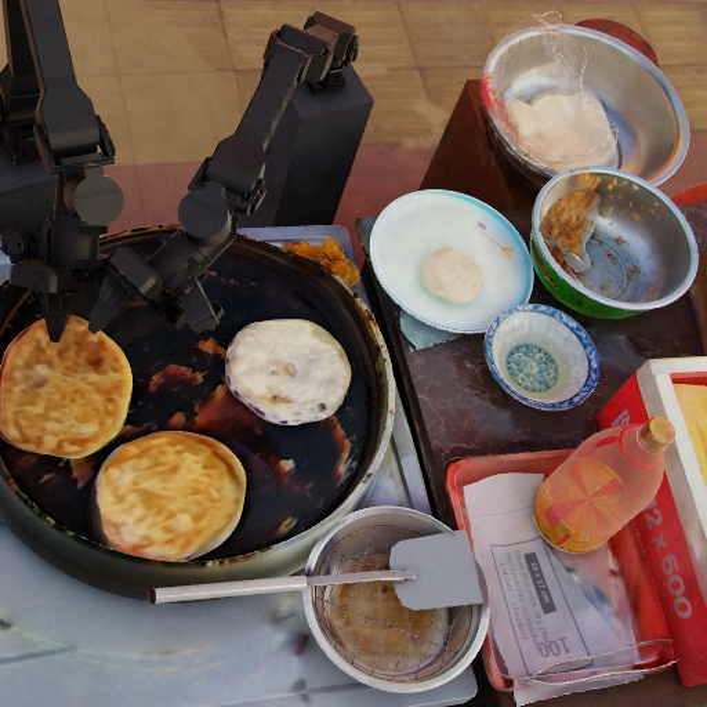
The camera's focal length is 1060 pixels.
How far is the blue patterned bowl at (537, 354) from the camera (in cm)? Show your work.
Actual span: about 17.7 cm
Edge pixels: (498, 313), (585, 400)
Span in pixels = sqrt((585 - 498)^2 + (400 - 313)^2) = 123 px
Depth = focal length * actual span / span in pixels = 1060 * 17.7 / 123 = 152.5 cm
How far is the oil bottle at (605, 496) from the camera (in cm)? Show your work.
Actual span: about 10.9 cm
Edge pixels: (570, 455), (627, 521)
Span in pixels = sqrt((627 - 570)^2 + (521 - 455)^2) = 87 px
Depth = focal length * actual span / span in pixels = 1060 * 10.9 / 87 = 132.8 cm
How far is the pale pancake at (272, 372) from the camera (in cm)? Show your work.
Actual span: about 17.6 cm
Edge pixels: (225, 372), (350, 372)
Span in pixels = 350 - 225 = 125 px
Depth = focal length * actual span / span in pixels = 1060 * 17.6 / 125 = 149.2 cm
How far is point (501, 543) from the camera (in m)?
1.431
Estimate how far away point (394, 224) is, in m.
1.655
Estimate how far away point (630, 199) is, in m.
1.727
